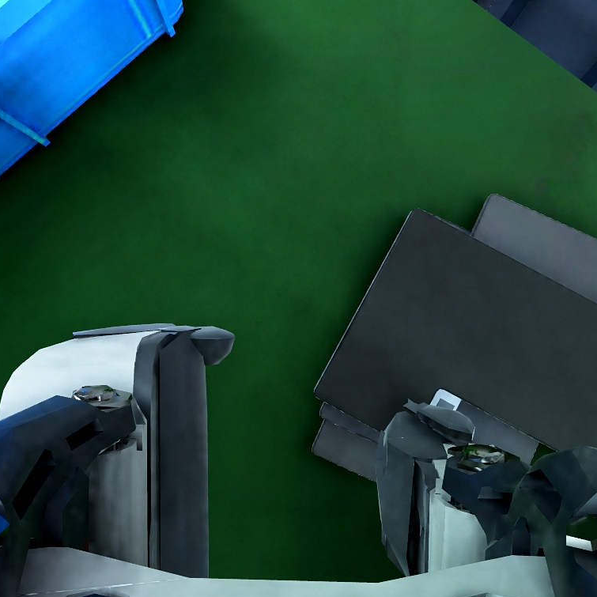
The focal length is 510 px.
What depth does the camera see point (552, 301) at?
14.2 centimetres.
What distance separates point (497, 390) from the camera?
14.2 centimetres.
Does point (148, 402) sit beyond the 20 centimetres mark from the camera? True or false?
False.
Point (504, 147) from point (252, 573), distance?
15.6 centimetres.
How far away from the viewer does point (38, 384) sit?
6.9 centimetres.
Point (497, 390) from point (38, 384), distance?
11.8 centimetres.
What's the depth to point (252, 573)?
15.7 centimetres.
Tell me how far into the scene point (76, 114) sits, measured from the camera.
16.7 centimetres.
